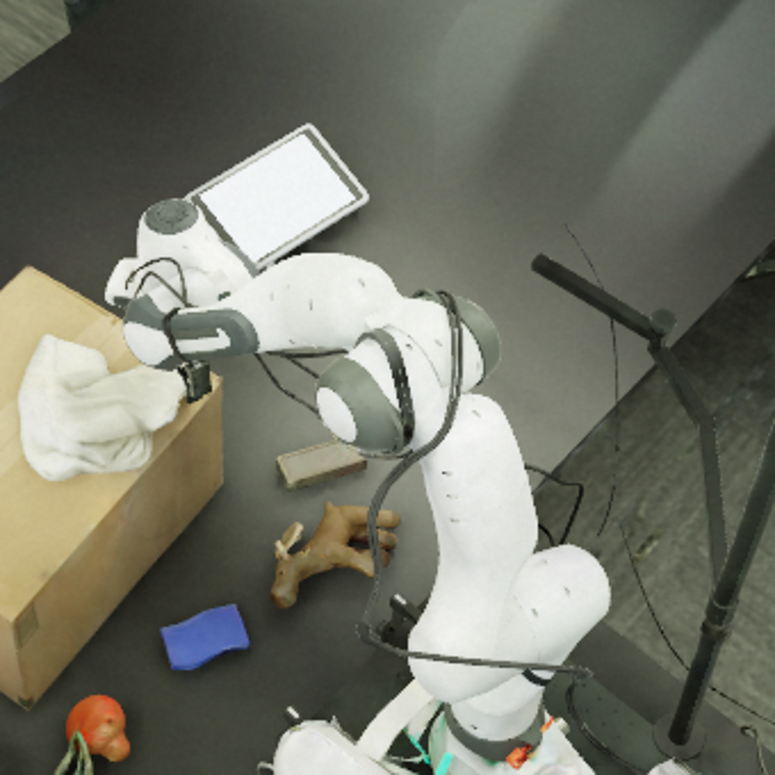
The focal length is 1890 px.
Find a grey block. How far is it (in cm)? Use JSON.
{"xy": [320, 470], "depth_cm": 286.6}
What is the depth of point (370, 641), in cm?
202.6
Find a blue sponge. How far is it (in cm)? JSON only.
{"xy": [208, 643], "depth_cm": 269.0}
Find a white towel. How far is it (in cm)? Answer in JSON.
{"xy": [108, 427], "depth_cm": 258.3}
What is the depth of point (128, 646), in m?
2.70
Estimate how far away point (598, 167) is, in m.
3.31
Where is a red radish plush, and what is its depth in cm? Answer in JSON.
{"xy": [105, 739], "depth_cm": 256.3}
